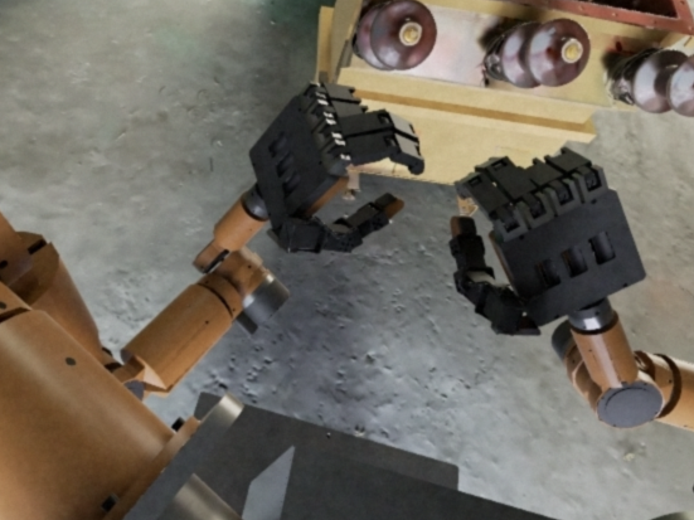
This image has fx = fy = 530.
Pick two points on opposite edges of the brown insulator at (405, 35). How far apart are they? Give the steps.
True span: about 17.5 cm
Endpoints: (356, 35), (436, 35)
Span in the image = 436 - 356 = 80 px
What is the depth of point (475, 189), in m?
0.59
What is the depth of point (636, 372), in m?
0.61
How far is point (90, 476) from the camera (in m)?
0.34
